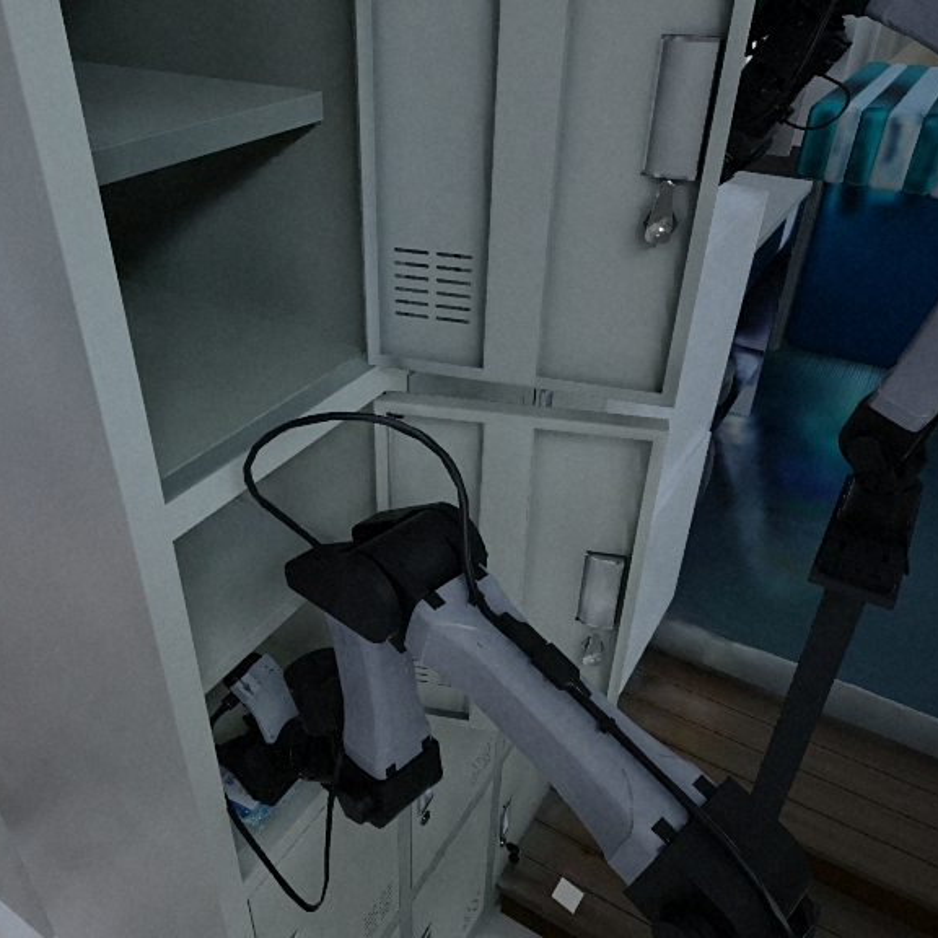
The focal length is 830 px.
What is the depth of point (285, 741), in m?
0.804
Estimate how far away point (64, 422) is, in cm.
51.5
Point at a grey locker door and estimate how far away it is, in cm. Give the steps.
Location: (621, 196)
Endpoints: (363, 204), (714, 204)
Span in the image = 714 - 363 = 351 px
Real span ≈ 25.8 cm
Depth = focal length * real span / span in the image = 830 * 25.8 / 351 = 61.0 cm
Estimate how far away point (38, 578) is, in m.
0.650
